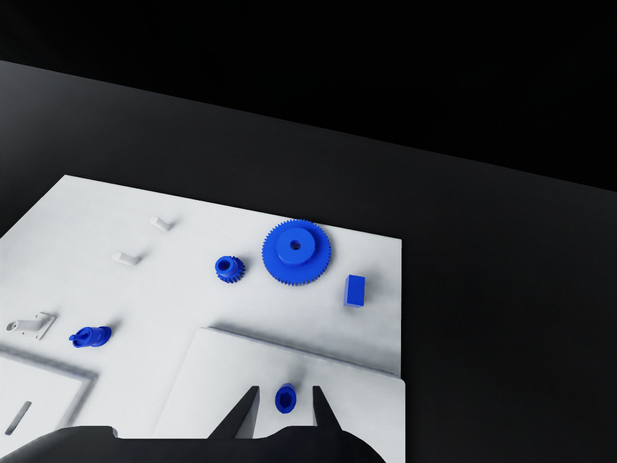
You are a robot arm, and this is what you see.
### Depth reading at the blue stepped cylinder at (96,339)? Roughly is fine.
About 14 centimeters from the camera.

### From the surface at (309,316), how far is the small blue gear at (225,273)? Roughly is fine.
They're about 8 centimeters apart.

### How far does the large blue gear at (288,272) lie from the point of view of this shot? Roughly is fine.
About 16 centimeters.

### I'd like to know the distance between the large blue gear at (288,272) and the blue stepped cylinder at (96,339). Roughly is fine.
That's roughly 15 centimeters.

